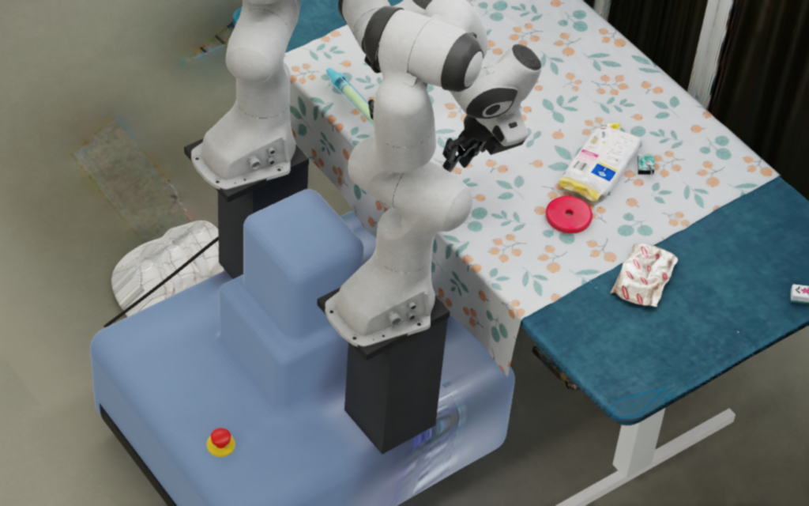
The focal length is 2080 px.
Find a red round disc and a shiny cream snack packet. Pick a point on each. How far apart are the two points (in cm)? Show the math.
Red round disc: at (580, 211), depth ≈ 434.3 cm
Shiny cream snack packet: at (648, 277), depth ≈ 420.5 cm
Offset across the image ≈ 18.6 cm
Depth offset = 434.3 - 420.5 = 13.8 cm
Total distance = √(offset across the image² + depth offset²) = √(18.6² + 13.8²) = 23.2 cm
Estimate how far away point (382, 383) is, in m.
4.229
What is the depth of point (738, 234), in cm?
434.5
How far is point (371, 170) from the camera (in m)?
3.850
